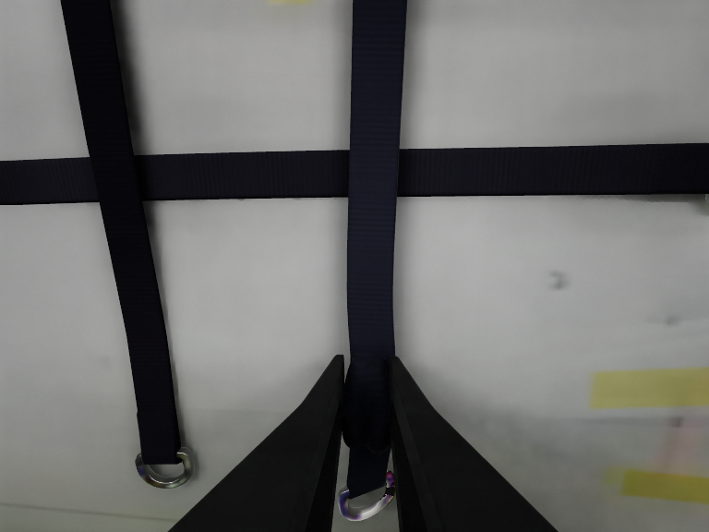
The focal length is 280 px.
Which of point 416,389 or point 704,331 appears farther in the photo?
point 704,331

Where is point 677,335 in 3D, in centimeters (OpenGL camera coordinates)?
(12.5, -2.7, -11.0)

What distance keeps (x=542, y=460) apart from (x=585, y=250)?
92 millimetres

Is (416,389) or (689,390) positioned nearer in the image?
(416,389)

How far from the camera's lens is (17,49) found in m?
0.101

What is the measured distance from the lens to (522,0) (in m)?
0.091

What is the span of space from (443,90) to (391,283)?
6.8 cm

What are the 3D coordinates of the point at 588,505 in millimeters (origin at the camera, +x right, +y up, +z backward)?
(104, -107, -126)

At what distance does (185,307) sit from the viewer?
0.117m

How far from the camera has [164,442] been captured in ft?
0.407

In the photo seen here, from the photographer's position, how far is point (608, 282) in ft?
0.352

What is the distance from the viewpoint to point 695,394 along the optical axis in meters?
0.114

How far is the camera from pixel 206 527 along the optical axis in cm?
4.0

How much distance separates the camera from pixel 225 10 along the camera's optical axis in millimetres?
96

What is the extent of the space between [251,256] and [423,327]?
0.242 ft

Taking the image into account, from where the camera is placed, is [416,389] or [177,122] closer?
[416,389]

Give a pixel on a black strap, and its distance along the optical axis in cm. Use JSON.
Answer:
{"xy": [385, 75], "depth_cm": 9.0}

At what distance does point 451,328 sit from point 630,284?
0.222 feet
